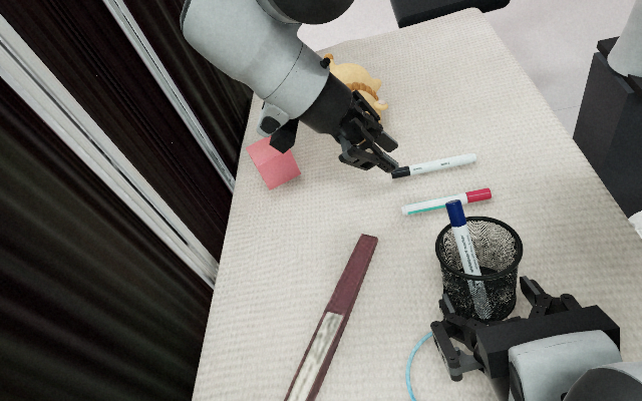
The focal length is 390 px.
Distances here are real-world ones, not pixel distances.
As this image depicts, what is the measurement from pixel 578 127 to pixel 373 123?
58.5cm

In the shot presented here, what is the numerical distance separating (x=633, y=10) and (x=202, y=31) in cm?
69.1

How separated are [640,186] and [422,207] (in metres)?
0.57

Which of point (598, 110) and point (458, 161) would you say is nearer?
point (458, 161)

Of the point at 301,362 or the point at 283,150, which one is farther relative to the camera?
the point at 283,150

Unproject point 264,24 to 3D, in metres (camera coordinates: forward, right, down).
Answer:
(0.430, -0.063, -0.197)

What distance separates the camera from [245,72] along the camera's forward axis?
44.7 cm

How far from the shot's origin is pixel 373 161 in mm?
528

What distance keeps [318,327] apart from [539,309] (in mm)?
266

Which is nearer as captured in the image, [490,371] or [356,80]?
[490,371]

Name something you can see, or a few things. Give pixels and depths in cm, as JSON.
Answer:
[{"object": "black mesh pen cup", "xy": [499, 290], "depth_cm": 40.9}, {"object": "white marker", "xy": [410, 208], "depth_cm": 60.2}, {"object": "dark red strip", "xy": [303, 378], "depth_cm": 47.6}, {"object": "light blue ring", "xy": [409, 385], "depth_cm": 44.7}]

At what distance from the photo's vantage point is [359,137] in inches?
20.92

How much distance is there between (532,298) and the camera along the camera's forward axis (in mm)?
415

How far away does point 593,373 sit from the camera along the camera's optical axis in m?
0.19

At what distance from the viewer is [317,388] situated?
0.47 meters

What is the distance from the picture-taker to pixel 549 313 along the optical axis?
0.40 metres

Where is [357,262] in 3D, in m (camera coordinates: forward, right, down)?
(0.571, 0.054, 0.091)

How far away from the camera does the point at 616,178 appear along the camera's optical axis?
2.638ft
